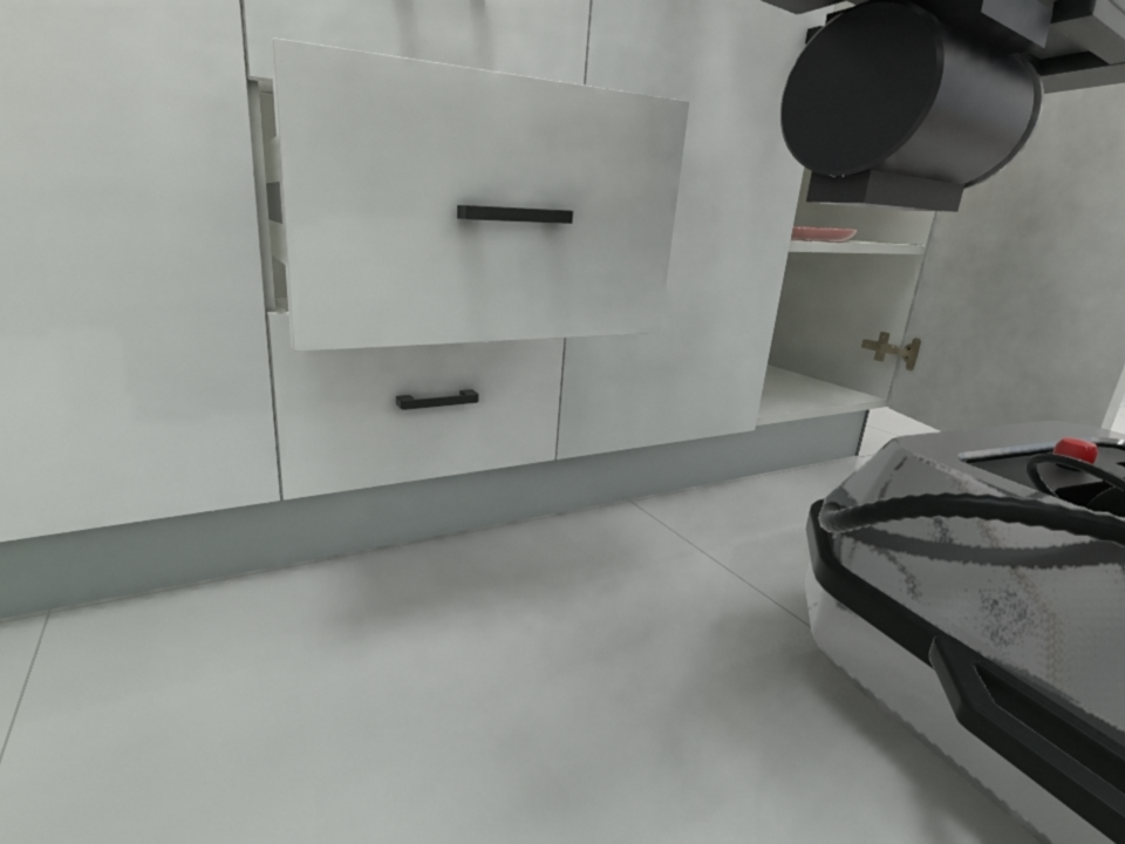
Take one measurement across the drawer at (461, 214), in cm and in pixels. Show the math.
True size ≈ 22.2 cm
Edges: (445, 343), (480, 69)
Apparent size = √((480 − 445)² + (343 − 69)²) = 276 px
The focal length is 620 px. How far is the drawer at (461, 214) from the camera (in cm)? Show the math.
Distance = focal length × true size ÷ apparent size = 620 × 22.2 ÷ 276 = 49.9 cm
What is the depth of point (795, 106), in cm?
46.4
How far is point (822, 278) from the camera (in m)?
1.332
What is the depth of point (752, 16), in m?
0.808
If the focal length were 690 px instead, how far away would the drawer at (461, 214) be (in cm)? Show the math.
Distance = focal length × true size ÷ apparent size = 690 × 22.2 ÷ 276 = 55.5 cm
